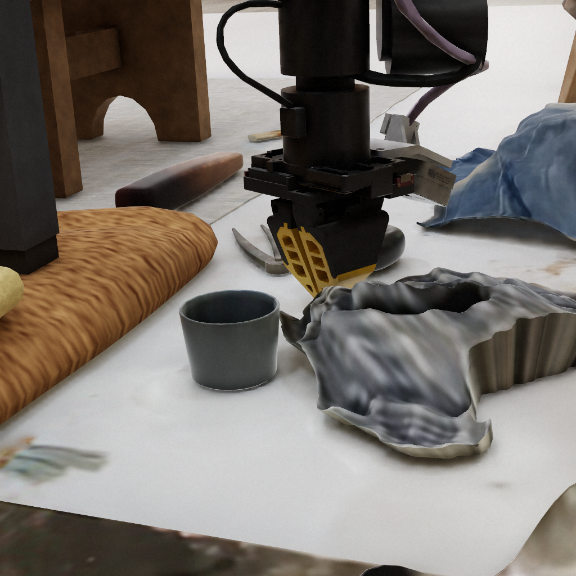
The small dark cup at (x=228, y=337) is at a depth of 22.1 inches.
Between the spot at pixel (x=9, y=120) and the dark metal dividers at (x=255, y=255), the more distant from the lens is the dark metal dividers at (x=255, y=255).
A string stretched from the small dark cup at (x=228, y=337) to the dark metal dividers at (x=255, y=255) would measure 9.8 inches.
